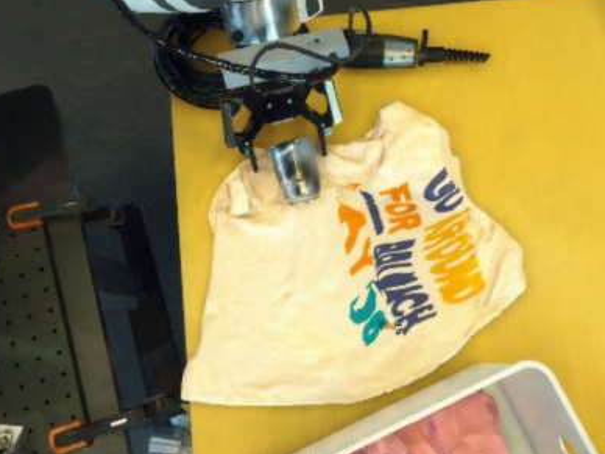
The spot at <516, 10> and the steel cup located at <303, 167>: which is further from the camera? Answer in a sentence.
Out of the spot at <516, 10> and the steel cup located at <303, 167>, the one further from the camera is the spot at <516, 10>.

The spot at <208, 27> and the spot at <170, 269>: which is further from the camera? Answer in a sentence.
Out of the spot at <208, 27> and the spot at <170, 269>, the one further from the camera is the spot at <170, 269>.

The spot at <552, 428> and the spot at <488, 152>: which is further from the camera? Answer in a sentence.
Out of the spot at <552, 428> and the spot at <488, 152>, the one further from the camera is the spot at <488, 152>.

